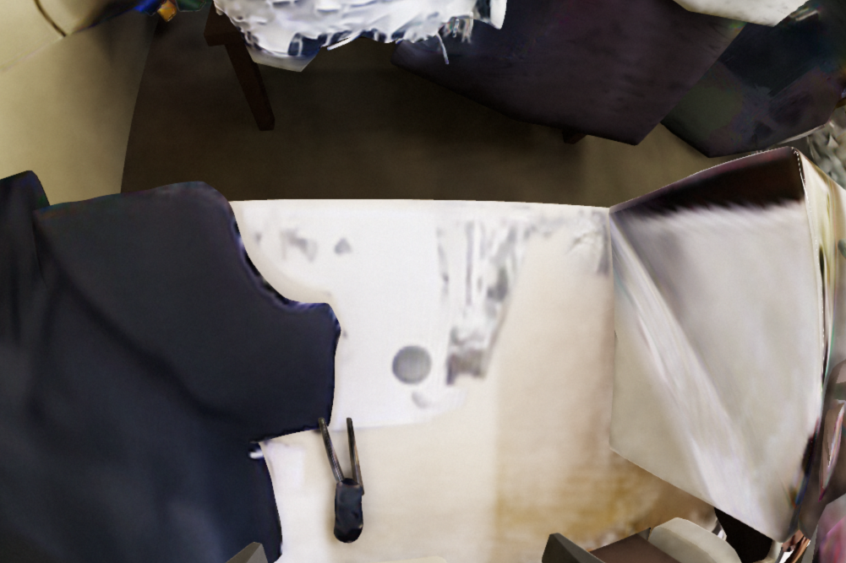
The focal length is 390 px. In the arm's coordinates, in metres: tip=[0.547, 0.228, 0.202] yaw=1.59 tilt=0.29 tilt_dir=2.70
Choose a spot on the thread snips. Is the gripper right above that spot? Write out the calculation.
Thread snips: at (345, 517)
Where the gripper would land: (375, 448)
Offset right in the image: about -0.019 m
Offset up in the image: about -0.038 m
Image right, in the arm's axes = (cos(yaw), sin(yaw)) = (cos(1.59), sin(1.59)) = (-0.019, 1.000)
Image up, in the arm's axes = (-sin(yaw), cos(yaw)) = (-1.000, -0.019)
Move = offset right * image right + offset up * image up = -0.019 * (-0.019, 1.000) + (-0.038) * (-1.000, -0.019) = (0.038, -0.018) m
Target = tip + move = (0.547, 0.228) + (0.038, -0.018) = (0.585, 0.210) m
Distance to move = sqrt(0.038^2 + (-0.018)^2) = 0.042 m
Lined up (within 0.02 m)? 0.042 >= 0.02, so no
